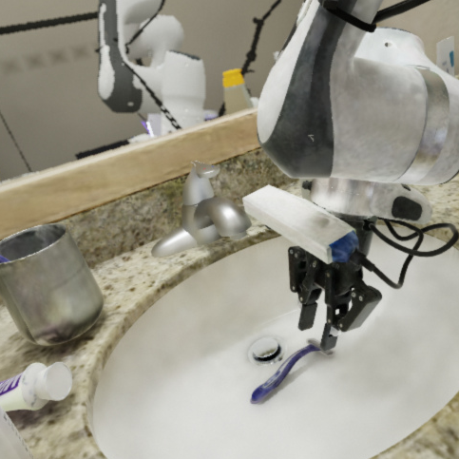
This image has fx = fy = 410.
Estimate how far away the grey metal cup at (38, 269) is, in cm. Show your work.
Real size ≈ 13.0 cm
Endpoints: (18, 231), (74, 338)
Size in the image = sqrt((74 - 18)^2 + (338 - 231)^2) = 121 px
Depth = focal length * real size / size in the image = 410 * 13.0 / 121 = 44.0 cm
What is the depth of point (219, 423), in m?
0.489
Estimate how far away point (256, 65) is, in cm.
64.4
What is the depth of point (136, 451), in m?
0.414
